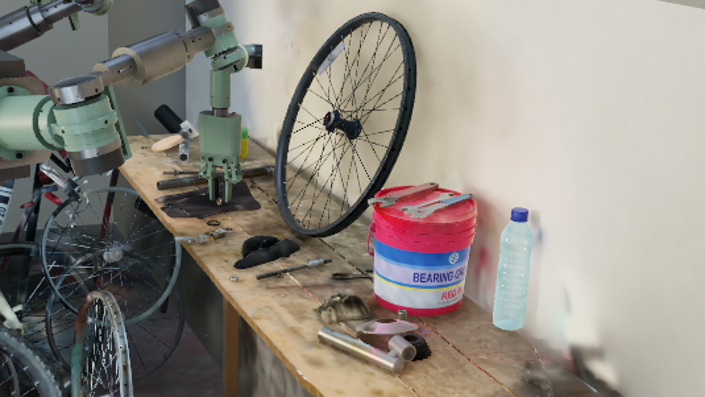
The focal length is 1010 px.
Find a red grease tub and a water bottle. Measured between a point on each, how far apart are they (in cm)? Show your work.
Red grease tub: pixel (426, 271), depth: about 183.2 cm
Water bottle: pixel (513, 297), depth: about 180.6 cm
Difference across the image: about 16.2 cm
Depth difference = 183.2 - 180.6 = 2.6 cm
Total distance = sqrt(difference across the image^2 + depth difference^2) = sqrt(16.2^2 + 2.6^2) = 16.4 cm
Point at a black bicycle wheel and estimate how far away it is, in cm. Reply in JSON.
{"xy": [327, 56], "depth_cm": 240.1}
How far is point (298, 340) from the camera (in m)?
1.733
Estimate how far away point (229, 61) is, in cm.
194.1
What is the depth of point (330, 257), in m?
2.127
